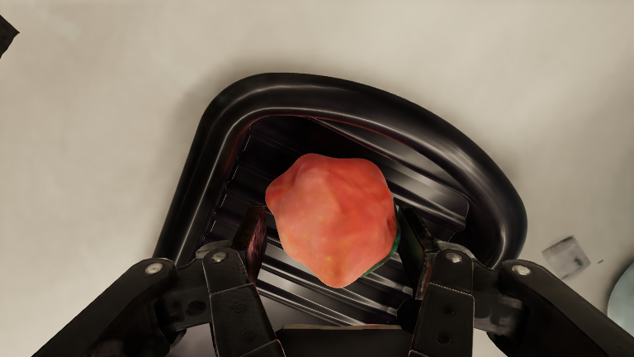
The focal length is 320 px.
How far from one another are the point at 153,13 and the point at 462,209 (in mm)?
173

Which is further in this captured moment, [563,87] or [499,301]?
[563,87]

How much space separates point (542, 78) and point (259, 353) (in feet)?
0.530

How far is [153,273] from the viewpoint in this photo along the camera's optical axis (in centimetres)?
9.3

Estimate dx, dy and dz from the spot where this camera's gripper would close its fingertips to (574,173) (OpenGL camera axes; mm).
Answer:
(124, 22, -8)

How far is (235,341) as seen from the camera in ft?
0.219

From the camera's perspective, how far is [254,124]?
5.90 inches

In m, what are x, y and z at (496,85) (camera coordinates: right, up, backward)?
(0.082, 0.043, -0.145)

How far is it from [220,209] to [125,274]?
0.075 metres

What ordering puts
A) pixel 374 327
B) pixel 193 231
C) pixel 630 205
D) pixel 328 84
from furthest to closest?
pixel 630 205 > pixel 193 231 > pixel 328 84 > pixel 374 327

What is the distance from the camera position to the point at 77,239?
0.585 feet

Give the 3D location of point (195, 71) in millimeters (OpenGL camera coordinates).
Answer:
(-56, 49, -145)

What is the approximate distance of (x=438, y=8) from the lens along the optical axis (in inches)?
5.31

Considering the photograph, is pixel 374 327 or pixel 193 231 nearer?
pixel 374 327

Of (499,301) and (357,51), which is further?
(357,51)

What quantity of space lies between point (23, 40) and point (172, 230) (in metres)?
0.108

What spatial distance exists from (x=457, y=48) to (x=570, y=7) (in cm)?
4.7

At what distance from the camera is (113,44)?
14.2 cm

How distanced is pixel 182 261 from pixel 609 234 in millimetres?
222

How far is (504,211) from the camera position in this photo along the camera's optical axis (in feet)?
0.438

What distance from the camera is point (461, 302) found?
7.7cm

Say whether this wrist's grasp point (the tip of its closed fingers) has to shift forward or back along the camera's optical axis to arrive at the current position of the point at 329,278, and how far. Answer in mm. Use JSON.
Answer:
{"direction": "back", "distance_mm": 27}

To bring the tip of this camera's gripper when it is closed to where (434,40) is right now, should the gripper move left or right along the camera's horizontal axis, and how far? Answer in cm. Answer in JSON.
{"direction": "right", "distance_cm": 4.5}

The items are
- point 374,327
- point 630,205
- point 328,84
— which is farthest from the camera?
point 630,205

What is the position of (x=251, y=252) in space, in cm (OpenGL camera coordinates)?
(-2.4, -2.7, -11.5)

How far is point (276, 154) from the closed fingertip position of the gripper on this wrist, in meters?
0.041

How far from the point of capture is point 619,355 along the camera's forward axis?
0.067 metres
